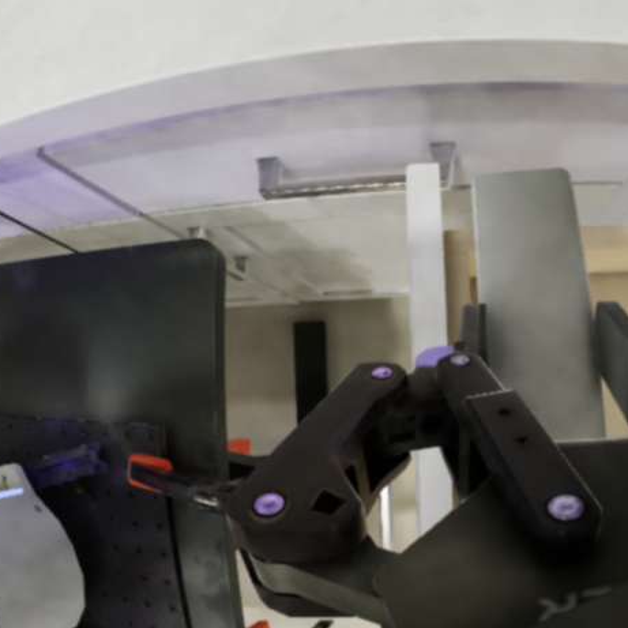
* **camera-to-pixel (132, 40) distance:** 24.6 cm
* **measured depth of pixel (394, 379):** 11.6 cm
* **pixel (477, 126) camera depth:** 31.4 cm
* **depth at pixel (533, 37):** 18.9 cm
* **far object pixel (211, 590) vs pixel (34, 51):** pixel (211, 590)
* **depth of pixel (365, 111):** 30.4 cm
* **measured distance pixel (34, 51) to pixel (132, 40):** 8.7 cm
